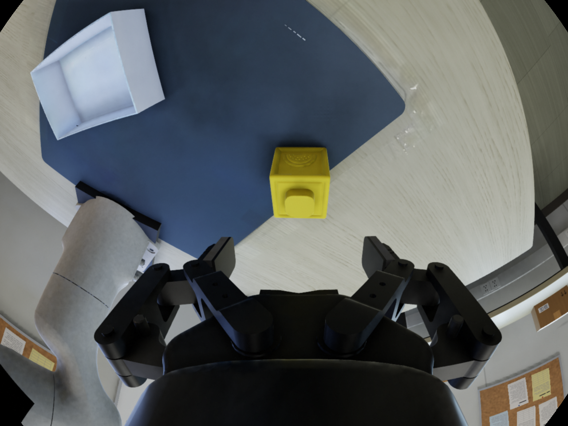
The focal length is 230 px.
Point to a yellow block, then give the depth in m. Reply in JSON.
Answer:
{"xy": [301, 172], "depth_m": 0.199}

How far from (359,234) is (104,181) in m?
0.393

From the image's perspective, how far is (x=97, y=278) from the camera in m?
0.240

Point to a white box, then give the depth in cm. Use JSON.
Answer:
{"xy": [101, 70], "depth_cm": 16.0}

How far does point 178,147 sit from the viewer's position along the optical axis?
9.25 inches

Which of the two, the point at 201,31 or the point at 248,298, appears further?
the point at 201,31

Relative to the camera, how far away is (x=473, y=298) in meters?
0.065

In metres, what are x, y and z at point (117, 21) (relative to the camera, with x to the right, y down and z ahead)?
(-0.128, -0.148, 0.101)

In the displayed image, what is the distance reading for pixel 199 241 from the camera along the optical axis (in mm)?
362

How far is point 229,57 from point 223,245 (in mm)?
157

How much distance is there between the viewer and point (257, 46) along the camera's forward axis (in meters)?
0.158

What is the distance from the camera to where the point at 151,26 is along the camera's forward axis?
0.138 meters

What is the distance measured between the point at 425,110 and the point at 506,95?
0.111 metres

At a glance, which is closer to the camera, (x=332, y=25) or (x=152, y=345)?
(x=152, y=345)

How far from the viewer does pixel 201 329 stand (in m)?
0.064

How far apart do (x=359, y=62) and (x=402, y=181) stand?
14.6 cm

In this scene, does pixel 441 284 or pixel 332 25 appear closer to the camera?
pixel 441 284

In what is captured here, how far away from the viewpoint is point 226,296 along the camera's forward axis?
7.5 cm

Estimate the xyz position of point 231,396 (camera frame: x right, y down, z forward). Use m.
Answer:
(-0.006, 0.022, 0.021)
